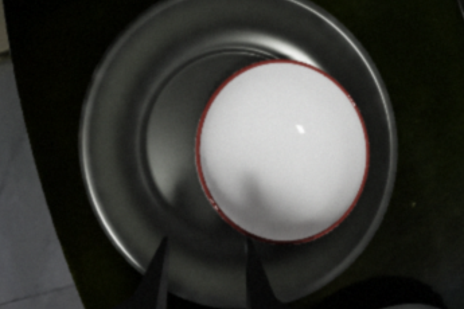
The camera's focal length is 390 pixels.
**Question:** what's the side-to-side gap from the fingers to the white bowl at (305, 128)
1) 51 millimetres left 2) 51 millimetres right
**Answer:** 2

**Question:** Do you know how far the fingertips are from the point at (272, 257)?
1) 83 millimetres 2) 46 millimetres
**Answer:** 1

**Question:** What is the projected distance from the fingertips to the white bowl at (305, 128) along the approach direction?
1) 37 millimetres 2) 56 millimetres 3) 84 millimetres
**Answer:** 3

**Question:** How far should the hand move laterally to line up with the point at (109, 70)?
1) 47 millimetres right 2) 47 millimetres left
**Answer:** 2

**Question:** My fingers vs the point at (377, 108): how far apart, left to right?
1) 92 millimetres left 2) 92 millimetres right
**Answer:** 2

